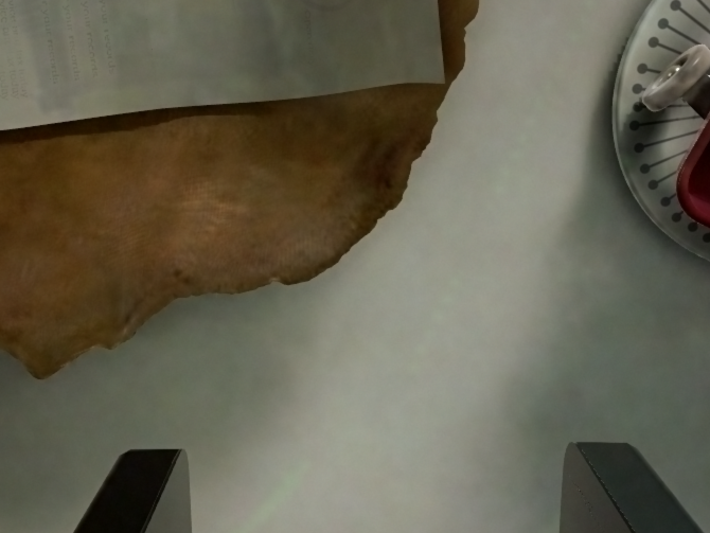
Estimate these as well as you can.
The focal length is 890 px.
1. can u tell if the spot at pixel (582, 59) is left or right of gripper
Right
2. Report the spot at pixel (582, 59)'s offset above or below the gripper's aim line in the end effector's frame.
Up 52 millimetres
3. By how much should the gripper move forward to bring its tips level with the spot at pixel (582, 59)?
Roughly 194 millimetres
